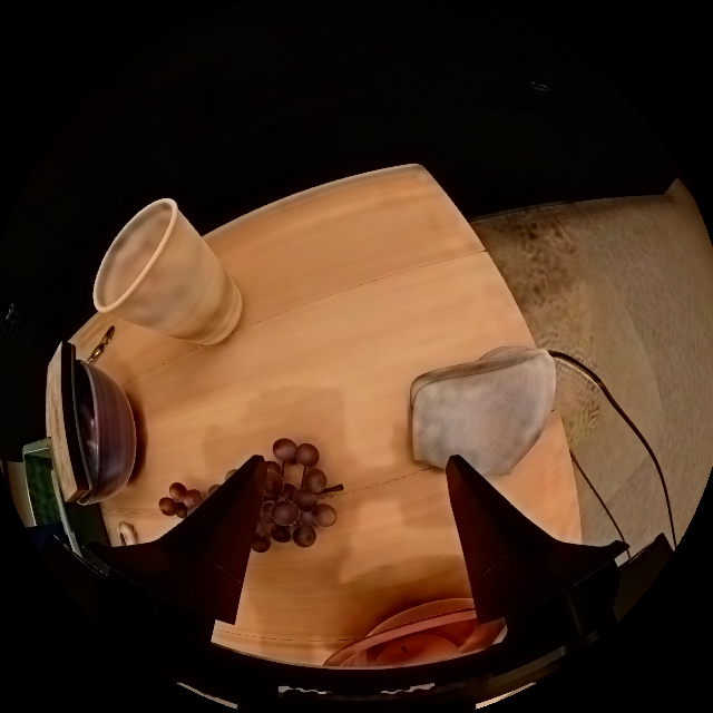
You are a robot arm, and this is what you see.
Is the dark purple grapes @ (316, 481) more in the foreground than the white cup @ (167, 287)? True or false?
False
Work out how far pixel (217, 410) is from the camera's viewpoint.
It's roughly 190 millimeters from the lens.
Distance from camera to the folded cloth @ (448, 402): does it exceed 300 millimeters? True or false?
False
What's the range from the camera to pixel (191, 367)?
The depth is 203 millimeters.
